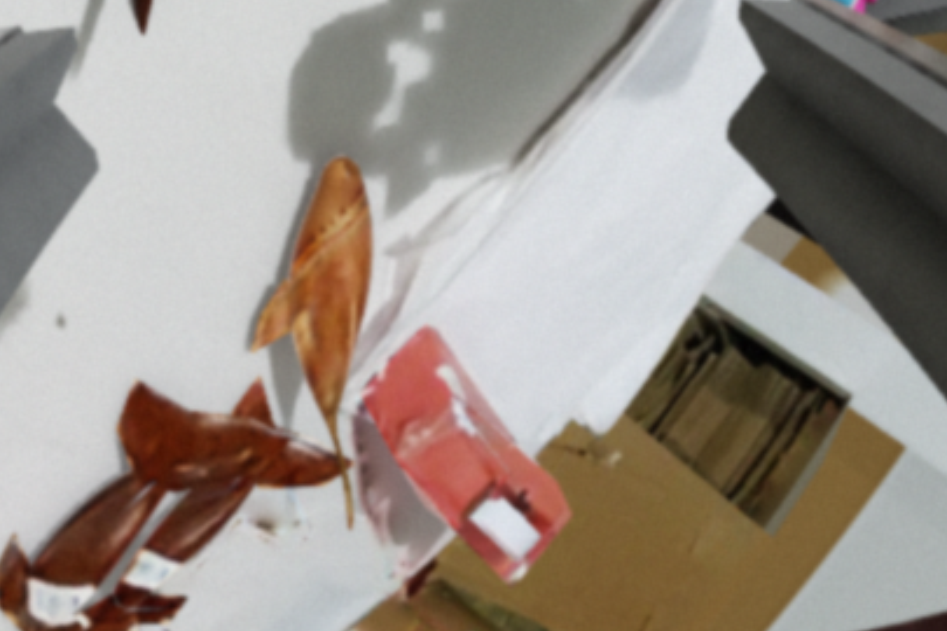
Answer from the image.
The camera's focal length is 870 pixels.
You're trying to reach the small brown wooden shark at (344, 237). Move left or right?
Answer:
Left
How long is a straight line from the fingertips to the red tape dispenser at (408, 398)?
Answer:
42.0 centimeters
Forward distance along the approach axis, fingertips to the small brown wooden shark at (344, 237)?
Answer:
23.4 centimeters
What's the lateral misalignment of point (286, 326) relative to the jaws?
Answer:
Left 5.8 centimeters
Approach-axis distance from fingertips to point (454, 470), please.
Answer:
27.9 centimeters
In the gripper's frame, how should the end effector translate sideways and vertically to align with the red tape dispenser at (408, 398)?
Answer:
Right 0.1 centimeters, then down 29.7 centimeters
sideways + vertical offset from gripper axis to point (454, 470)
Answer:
Right 2.8 centimeters, then down 34.0 centimeters
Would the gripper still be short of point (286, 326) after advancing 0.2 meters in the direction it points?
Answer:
Yes
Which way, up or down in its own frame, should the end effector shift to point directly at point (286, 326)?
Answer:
Down
